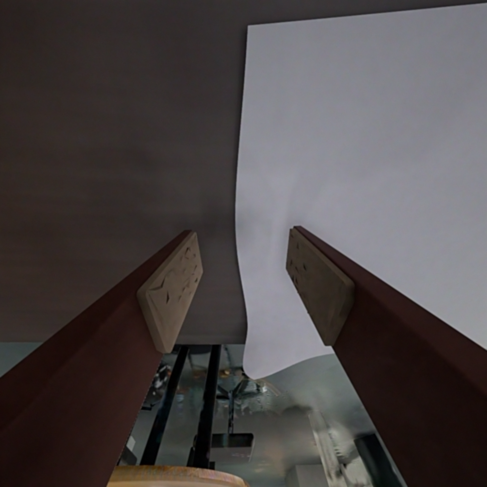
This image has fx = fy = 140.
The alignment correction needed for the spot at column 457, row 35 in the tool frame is 8.2 centimeters to the right and 8.2 centimeters up.
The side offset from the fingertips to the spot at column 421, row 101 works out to 7.8 centimeters to the right.
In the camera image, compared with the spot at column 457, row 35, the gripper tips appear lower.
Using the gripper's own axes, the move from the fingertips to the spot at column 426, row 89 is 7.8 centimeters to the right, 6.7 centimeters up and 1.8 centimeters forward.
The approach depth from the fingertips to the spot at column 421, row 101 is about 1.8 centimeters.
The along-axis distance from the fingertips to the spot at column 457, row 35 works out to 1.8 centimeters.
